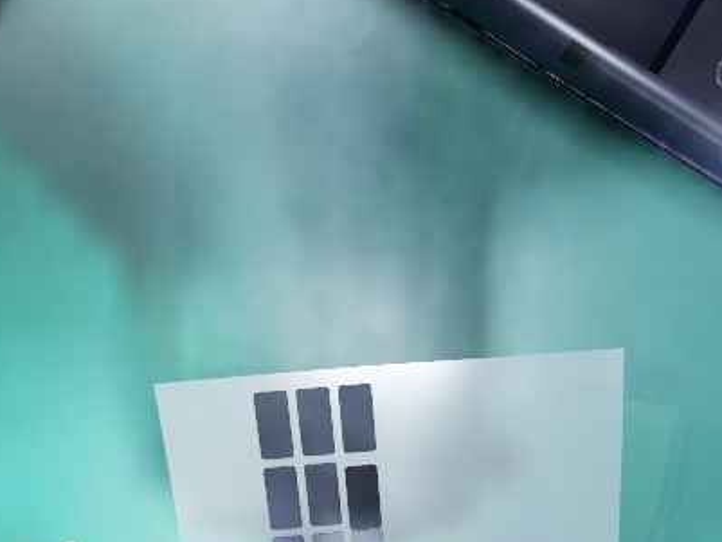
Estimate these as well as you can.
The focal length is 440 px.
1. How far off is the surface at (141, 472) from whoever took this picture?
106 mm
2. is the surface at (105, 152) further away than 50 mm from cam
yes
3. Depth estimate for the surface at (114, 119), please.
103 mm
4. More than 40 mm between the camera and the surface at (708, 144)?
yes
5. Looking at this photo, what's the depth of the surface at (254, 290)?
106 mm
6. What distance is the surface at (690, 323) from the camera at?
111 mm
7. i need the depth for the surface at (83, 159)
103 mm
